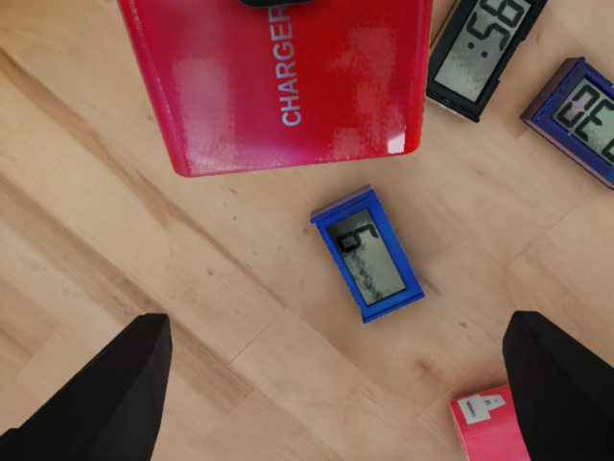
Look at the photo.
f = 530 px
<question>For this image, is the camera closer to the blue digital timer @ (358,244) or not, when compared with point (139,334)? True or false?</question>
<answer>False.</answer>
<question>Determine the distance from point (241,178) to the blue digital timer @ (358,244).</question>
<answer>2.6 in.</answer>
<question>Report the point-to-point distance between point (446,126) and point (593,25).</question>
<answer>3.1 in.</answer>
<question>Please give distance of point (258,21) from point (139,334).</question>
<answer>2.0 in.</answer>
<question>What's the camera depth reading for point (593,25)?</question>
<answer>9.5 in.</answer>
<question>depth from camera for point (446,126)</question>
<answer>10.0 in.</answer>
